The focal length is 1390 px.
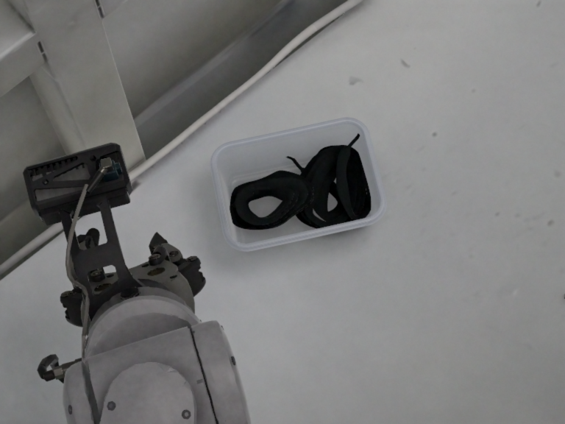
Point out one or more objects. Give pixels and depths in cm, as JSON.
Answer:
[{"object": "coiled black flat lace", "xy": [296, 190], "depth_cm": 120.4}, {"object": "white cable", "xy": [139, 169], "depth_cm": 123.1}]

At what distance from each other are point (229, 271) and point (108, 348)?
33.1 centimetres

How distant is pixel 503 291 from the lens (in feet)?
3.933

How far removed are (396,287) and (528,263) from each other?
4.60 inches

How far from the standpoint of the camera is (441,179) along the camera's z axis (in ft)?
4.047

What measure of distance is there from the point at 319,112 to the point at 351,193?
8.8cm

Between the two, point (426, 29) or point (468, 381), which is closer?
point (468, 381)

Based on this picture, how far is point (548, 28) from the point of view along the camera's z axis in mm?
1280

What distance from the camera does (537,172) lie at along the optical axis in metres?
1.234

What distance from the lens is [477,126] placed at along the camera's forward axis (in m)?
1.249

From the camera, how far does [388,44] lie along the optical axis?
127.8 cm

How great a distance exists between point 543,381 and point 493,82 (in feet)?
0.909

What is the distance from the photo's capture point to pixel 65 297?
0.997m

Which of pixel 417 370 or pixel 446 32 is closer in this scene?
pixel 417 370

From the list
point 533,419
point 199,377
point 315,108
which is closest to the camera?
point 199,377

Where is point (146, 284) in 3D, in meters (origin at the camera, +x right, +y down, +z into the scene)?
(-0.092, 0.049, 0.945)

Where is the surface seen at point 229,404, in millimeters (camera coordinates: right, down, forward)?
(-31, 112, 808)

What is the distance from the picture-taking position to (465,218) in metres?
1.221
